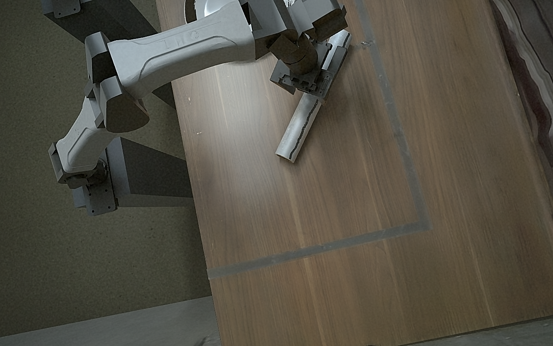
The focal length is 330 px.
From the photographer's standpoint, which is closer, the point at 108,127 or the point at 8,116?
the point at 108,127

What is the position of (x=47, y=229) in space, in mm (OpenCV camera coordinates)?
(-1172, 289, 1705)

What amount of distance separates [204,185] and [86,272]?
4.216 feet

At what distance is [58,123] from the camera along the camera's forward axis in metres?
1.756

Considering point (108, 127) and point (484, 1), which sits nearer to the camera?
point (108, 127)

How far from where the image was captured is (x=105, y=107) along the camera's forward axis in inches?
17.17

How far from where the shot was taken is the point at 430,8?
0.750 meters

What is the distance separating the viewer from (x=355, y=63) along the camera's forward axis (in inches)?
29.71

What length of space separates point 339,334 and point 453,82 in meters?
0.595

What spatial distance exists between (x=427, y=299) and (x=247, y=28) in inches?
24.68

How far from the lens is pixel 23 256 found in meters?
1.704

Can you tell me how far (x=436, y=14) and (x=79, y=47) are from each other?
1785 millimetres

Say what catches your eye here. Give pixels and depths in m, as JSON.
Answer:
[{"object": "white cylindrical roll", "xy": [308, 113], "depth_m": 0.709}]

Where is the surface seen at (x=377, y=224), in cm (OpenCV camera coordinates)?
(21.8, 11.1, 71.6)

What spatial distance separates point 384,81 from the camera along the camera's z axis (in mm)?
744

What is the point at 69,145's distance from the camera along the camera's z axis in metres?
0.590

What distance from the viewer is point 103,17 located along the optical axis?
903 millimetres

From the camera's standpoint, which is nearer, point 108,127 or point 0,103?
point 108,127
